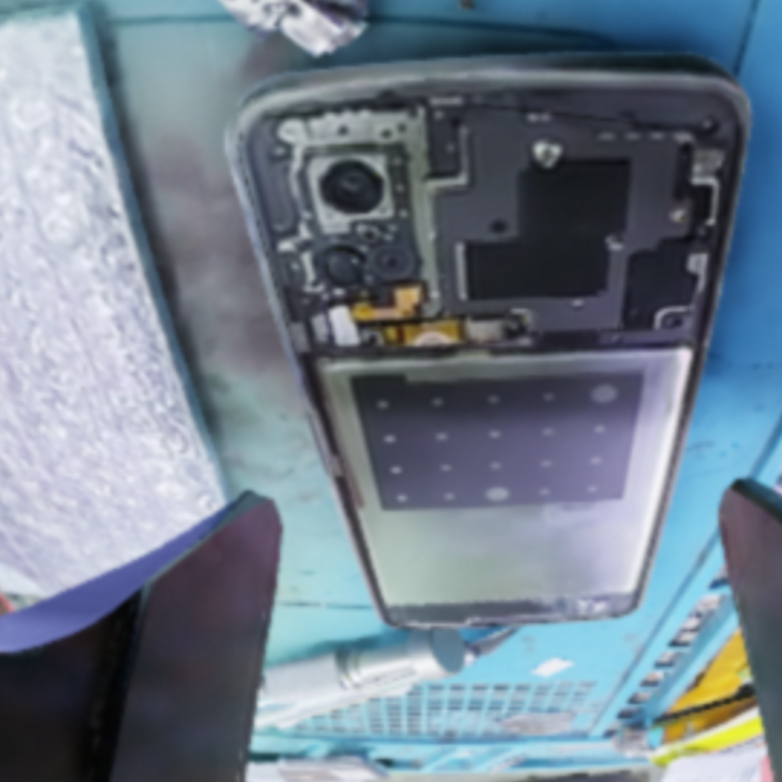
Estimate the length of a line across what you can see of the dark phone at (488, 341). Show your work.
Physical size ≈ 7.3 cm
Opposite edges: (286, 352), (712, 330)
Size in the image = √((712 - 286)² + (352 - 330)²) = 427 px
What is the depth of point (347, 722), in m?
0.298
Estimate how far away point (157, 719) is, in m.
0.089
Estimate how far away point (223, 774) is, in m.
0.109
